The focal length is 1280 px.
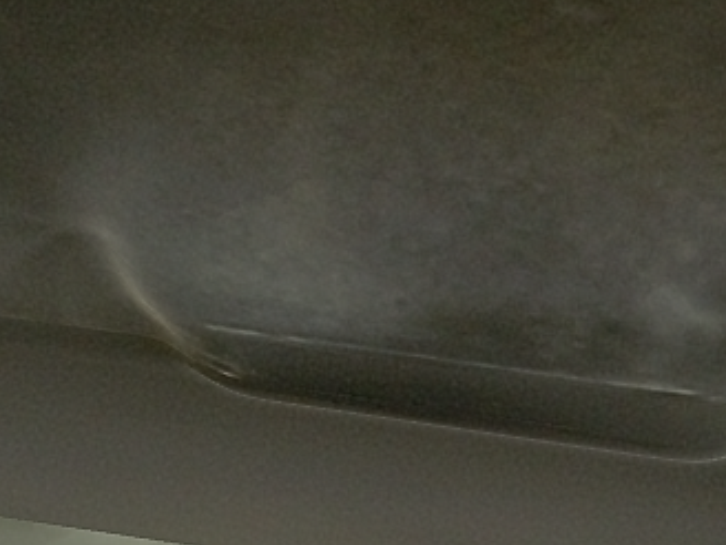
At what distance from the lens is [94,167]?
31.9 centimetres

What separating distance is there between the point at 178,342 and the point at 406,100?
0.149 meters

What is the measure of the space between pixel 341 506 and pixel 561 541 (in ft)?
0.362

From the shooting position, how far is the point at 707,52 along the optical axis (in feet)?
0.767

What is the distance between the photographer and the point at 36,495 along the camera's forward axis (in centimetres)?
80.7

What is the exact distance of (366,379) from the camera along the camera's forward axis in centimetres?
38.1

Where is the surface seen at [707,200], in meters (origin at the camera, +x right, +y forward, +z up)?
(0.075, 0.276, 0.016)

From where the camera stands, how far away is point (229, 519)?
0.761 meters

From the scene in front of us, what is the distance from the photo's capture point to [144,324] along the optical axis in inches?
15.87

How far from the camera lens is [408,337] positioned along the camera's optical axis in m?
0.341

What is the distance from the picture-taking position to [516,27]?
0.808 feet

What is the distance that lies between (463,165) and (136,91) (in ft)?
0.251

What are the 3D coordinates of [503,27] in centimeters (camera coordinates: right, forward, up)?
(2.7, 24.8, 4.8)

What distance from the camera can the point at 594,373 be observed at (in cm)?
33.5

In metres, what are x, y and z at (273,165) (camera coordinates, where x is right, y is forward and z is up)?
(-0.021, 0.304, 0.025)
